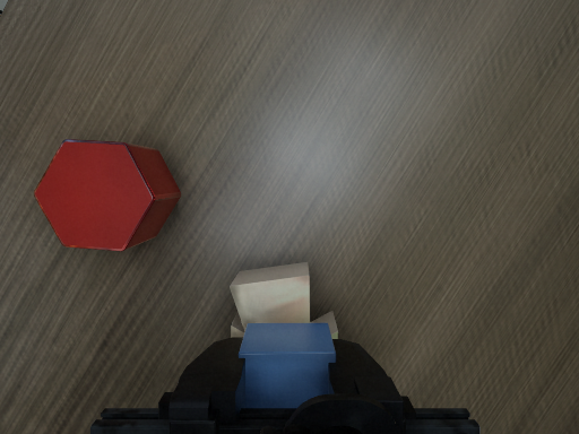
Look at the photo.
Question: Jaw opening for the red hexagonal block at 105,189? Report lengths in inches. A rough figure will do. Say it as you would aloud.
Answer: Two inches

Question: Please report the distance between the lens and the red hexagonal block at 105,189. Report lengths in inches. A rough figure will do. Say it as you would aloud.
Answer: Seven inches

